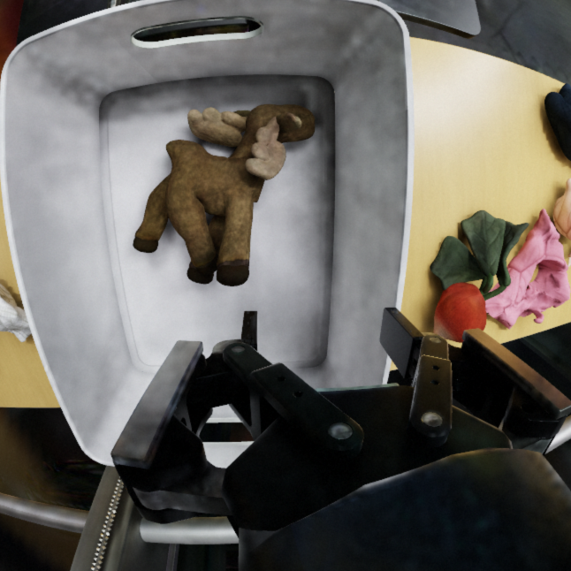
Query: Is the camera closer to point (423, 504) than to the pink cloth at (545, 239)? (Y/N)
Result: Y
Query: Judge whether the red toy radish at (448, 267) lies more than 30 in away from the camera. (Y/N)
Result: N
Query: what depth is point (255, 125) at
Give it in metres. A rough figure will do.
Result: ~0.26 m
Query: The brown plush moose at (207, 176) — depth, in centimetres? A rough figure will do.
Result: ~27 cm
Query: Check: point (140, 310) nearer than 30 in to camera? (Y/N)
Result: Y
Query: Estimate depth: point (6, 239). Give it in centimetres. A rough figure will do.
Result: ~31 cm
